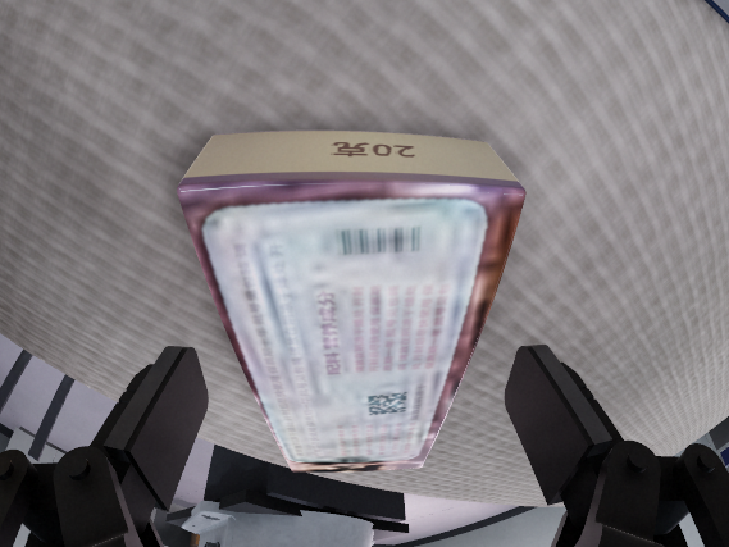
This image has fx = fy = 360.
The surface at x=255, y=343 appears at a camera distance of 75 mm.
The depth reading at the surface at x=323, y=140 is 64 mm.
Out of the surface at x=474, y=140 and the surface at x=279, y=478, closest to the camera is the surface at x=474, y=140.
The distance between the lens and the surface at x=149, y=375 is 69 mm.
